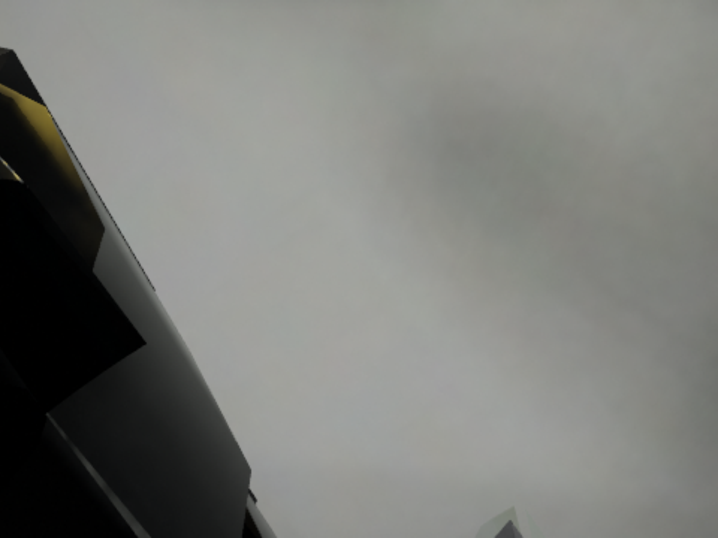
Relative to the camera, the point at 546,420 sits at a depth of 17.0 centimetres.
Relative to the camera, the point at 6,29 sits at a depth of 18.5 centimetres.
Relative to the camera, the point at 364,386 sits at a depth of 18.2 centimetres.
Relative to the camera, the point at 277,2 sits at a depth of 16.2 centimetres.
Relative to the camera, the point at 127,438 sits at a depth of 2.1 centimetres.
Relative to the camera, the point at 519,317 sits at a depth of 16.5 centimetres.
